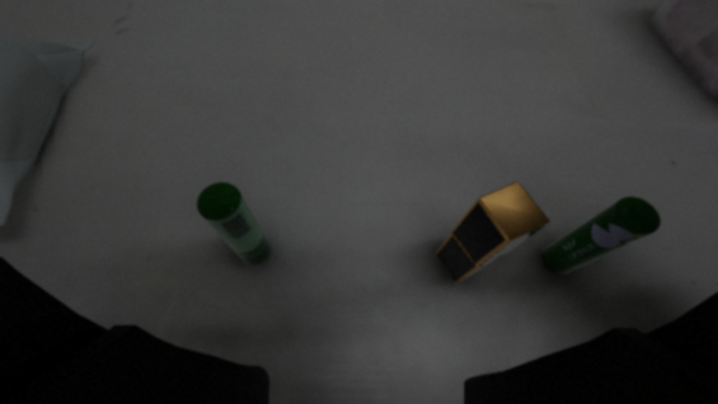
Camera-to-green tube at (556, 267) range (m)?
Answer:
Approximately 0.195 m.
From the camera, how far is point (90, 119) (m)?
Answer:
Approximately 0.243 m.
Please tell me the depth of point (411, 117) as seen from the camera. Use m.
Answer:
Approximately 0.259 m.
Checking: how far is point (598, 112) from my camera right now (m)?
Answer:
Approximately 0.271 m.
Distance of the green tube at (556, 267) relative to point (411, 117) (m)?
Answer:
Approximately 0.149 m.
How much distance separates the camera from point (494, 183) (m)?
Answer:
Approximately 0.233 m.
